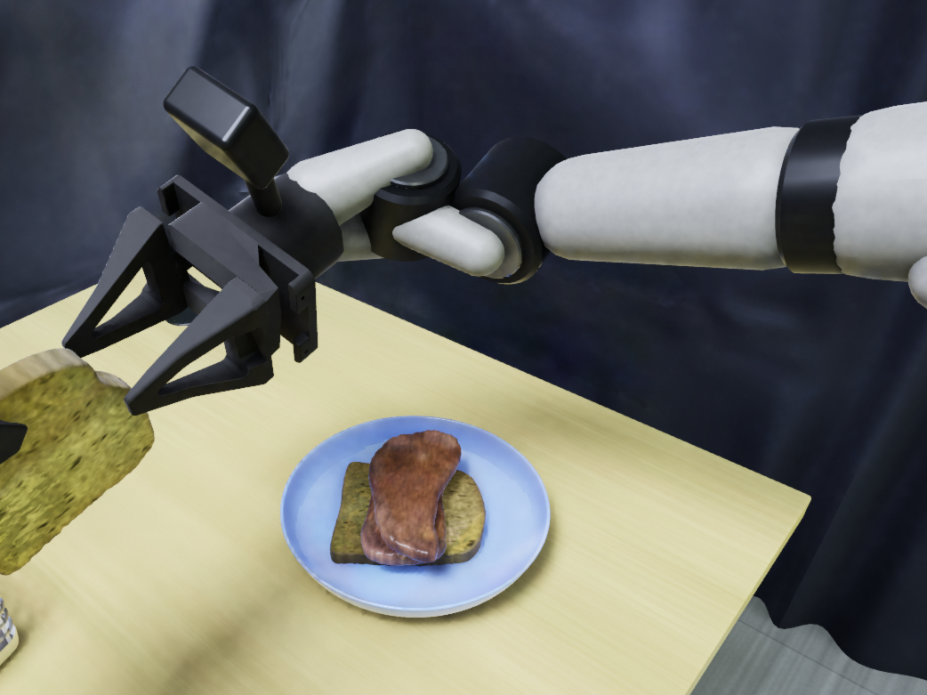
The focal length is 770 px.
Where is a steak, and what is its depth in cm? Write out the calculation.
Pixel: (417, 474)
Endpoints: (369, 481), (438, 498)
Size in the image = sqrt((438 - 369)^2 + (498 - 481)^2) = 71 px
Actual size: about 5.7 cm
Distance = focal length * actual size / size in the image = 770 * 5.7 / 71 = 61.8 cm
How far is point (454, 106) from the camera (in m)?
1.248
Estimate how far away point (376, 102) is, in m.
1.249
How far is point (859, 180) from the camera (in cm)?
29.4
